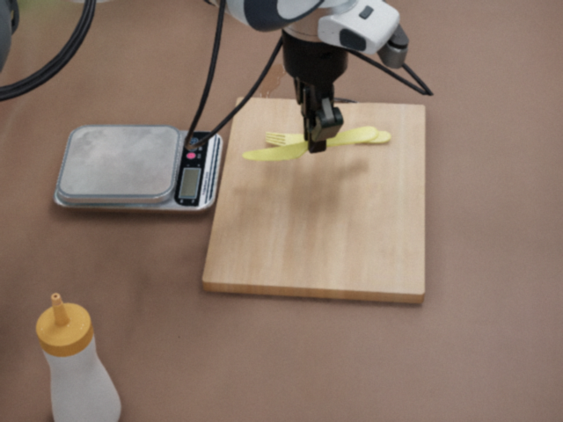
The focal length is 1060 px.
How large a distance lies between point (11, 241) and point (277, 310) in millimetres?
346

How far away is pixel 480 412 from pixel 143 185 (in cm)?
49.4

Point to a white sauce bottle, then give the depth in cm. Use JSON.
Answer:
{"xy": [83, 383], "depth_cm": 104.4}

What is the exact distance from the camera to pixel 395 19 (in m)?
1.15

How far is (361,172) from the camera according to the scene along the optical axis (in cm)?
134.4

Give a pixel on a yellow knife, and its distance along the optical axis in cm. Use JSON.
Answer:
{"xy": [281, 150], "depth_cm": 130.9}

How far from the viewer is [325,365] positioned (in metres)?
1.16

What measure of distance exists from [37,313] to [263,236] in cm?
27.9

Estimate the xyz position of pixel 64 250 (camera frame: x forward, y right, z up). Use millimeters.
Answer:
(1289, -264, -48)

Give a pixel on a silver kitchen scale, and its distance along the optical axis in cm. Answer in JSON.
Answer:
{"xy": [118, 174], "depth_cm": 133.1}

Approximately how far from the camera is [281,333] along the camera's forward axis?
1.19 m

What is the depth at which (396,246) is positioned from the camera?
4.117 ft

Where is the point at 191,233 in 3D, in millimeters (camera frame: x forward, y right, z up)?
(1303, -111, -28)

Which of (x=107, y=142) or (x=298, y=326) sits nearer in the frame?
(x=298, y=326)

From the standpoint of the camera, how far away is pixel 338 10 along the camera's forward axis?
1.12 metres

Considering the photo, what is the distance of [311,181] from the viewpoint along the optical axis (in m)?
1.33

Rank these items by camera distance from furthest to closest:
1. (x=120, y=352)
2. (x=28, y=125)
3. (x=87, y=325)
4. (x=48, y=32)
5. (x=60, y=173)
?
(x=48, y=32)
(x=28, y=125)
(x=60, y=173)
(x=120, y=352)
(x=87, y=325)

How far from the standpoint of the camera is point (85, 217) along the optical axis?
132.6 cm

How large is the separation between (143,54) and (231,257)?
0.44 meters

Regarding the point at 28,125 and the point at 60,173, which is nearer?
the point at 60,173
